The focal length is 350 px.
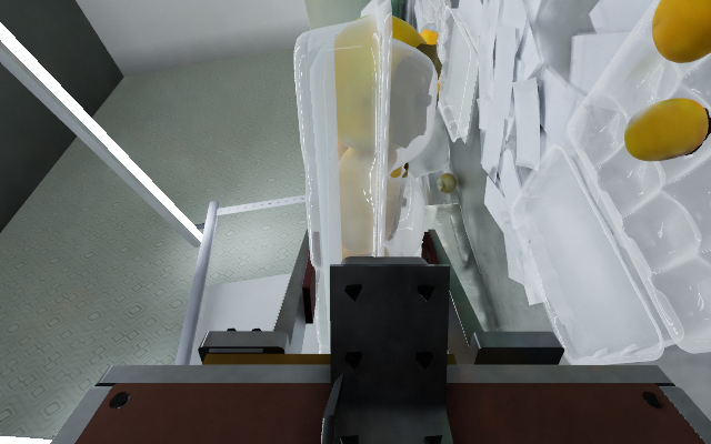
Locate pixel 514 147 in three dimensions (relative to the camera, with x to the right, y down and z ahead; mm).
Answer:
(238, -112, 516)

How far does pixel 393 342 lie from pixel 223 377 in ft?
0.153

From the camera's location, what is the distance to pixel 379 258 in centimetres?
9.3

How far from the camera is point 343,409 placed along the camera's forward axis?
0.081 metres

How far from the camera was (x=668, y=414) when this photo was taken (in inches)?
3.23

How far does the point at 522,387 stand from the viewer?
88 millimetres

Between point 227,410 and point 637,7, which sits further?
point 637,7

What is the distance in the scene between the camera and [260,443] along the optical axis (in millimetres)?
77

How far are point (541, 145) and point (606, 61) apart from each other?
14.1cm

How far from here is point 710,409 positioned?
0.263 meters

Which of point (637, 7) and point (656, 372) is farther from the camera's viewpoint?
point (637, 7)

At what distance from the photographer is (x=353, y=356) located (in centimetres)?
7.8

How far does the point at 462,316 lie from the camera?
0.404ft

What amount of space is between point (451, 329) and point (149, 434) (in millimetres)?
99

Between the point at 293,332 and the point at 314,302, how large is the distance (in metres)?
0.037

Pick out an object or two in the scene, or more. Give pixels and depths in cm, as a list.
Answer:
- paper (472, 8): 57.1 cm
- yellow-orange fruit (688, 128): 21.5 cm

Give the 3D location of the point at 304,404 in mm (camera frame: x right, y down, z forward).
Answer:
(-12, 45, 84)

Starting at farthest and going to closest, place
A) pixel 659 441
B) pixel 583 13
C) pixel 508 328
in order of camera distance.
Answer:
pixel 508 328
pixel 583 13
pixel 659 441
